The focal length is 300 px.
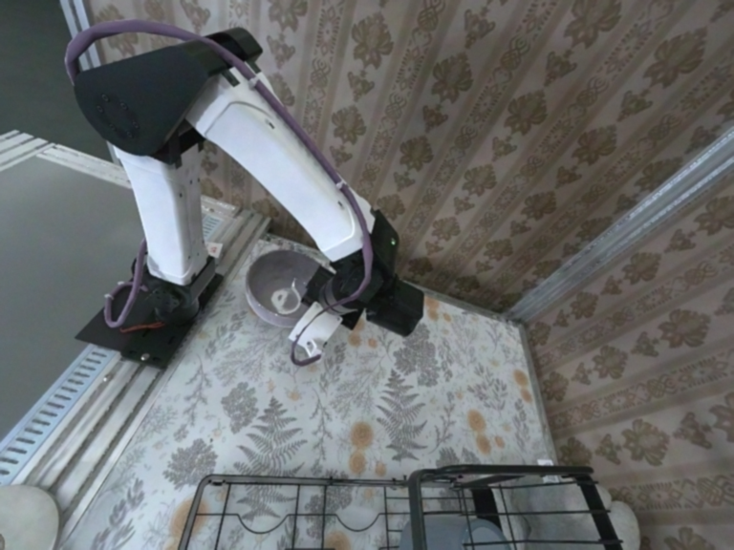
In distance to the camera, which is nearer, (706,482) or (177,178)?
(177,178)

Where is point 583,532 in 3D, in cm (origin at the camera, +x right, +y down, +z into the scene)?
(30.9, 36.8, 42.7)

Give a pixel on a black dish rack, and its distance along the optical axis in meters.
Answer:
(416, 478), 0.259 meters

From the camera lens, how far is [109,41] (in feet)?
1.751

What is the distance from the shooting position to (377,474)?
475 millimetres

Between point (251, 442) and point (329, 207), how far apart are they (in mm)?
382

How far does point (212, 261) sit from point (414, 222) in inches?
17.35

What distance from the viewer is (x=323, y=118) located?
57.1cm

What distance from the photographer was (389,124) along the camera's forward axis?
56.0cm

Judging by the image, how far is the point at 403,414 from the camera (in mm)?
549

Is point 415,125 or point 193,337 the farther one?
point 415,125

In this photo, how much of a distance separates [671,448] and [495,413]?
255 mm

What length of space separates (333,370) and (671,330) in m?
0.584

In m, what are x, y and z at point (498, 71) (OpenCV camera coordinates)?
(0.209, -0.325, 0.475)

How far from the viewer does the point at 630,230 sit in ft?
1.946

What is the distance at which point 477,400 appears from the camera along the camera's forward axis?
61.7cm

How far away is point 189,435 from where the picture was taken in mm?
431

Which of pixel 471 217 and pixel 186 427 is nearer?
pixel 186 427
